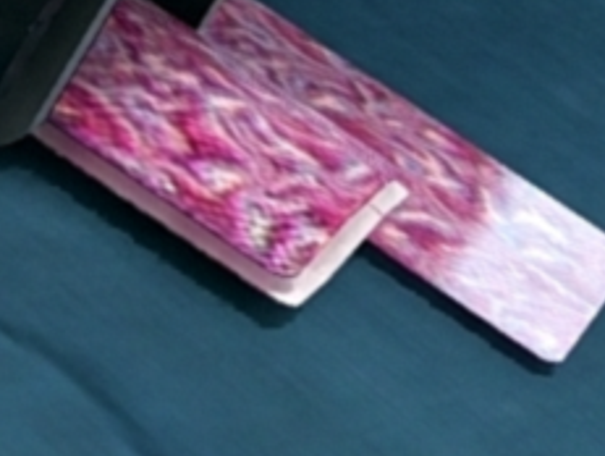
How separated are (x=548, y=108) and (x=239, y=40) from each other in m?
0.074

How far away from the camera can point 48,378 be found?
0.307m

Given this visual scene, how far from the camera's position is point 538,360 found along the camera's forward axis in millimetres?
382

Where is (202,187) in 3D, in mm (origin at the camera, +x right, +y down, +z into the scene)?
(-11, -5, 350)

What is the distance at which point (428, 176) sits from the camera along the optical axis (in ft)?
1.346

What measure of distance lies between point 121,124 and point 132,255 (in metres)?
0.018

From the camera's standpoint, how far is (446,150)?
0.423m

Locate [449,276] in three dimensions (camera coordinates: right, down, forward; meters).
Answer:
(0.018, 0.006, 0.383)

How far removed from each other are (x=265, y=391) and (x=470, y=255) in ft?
0.223

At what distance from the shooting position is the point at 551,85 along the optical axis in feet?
1.591

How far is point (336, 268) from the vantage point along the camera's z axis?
363 mm

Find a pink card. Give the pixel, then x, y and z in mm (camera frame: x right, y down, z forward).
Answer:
[200, 142], at (-12, -10, 357)

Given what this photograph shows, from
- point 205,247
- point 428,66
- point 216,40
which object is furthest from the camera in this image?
point 428,66

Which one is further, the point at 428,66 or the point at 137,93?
the point at 428,66

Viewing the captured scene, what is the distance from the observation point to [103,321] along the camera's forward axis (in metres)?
0.325

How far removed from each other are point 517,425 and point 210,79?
57 millimetres

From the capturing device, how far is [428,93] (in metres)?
0.449
